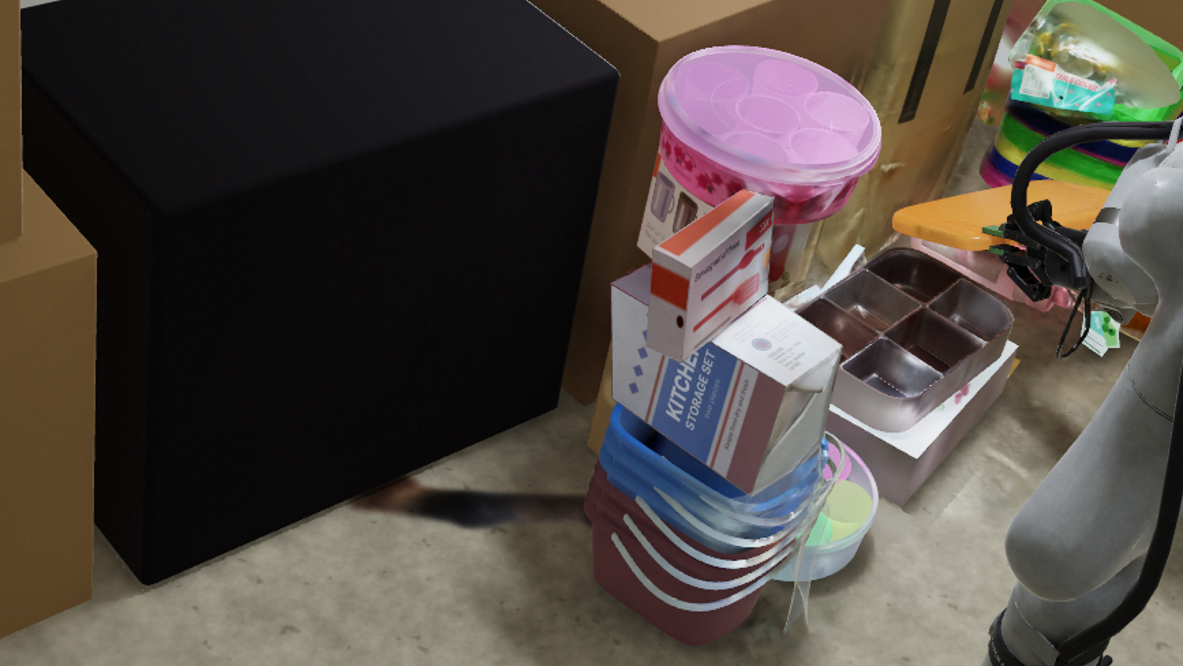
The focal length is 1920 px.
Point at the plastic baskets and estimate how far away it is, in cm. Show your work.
Location: (644, 489)
Endpoints: (586, 515), (818, 545)
Apparent span = √((818 − 586)² + (545 − 515)²) = 234 px
Actual span ≈ 26.4 cm
Depth = focal length × actual span / apparent span = 1920 × 26.4 / 234 = 216.6 cm
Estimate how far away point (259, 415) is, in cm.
208.2
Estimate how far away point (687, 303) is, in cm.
194.7
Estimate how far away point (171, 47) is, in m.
2.070
